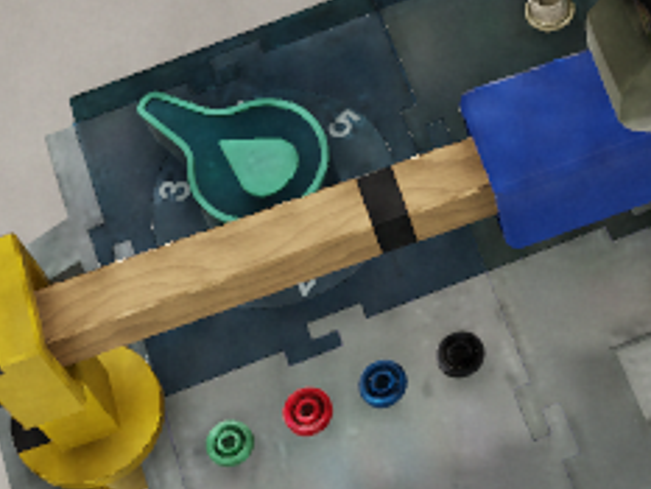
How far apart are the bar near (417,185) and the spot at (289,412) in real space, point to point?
0.085 metres.

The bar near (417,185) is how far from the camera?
0.470 metres.

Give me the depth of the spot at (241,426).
0.518 metres.

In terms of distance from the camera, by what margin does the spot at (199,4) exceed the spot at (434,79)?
0.141 metres.

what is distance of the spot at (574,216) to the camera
0.475 metres.

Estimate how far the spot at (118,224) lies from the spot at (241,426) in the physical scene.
0.081 metres.

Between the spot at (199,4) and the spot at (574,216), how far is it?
0.268 metres.

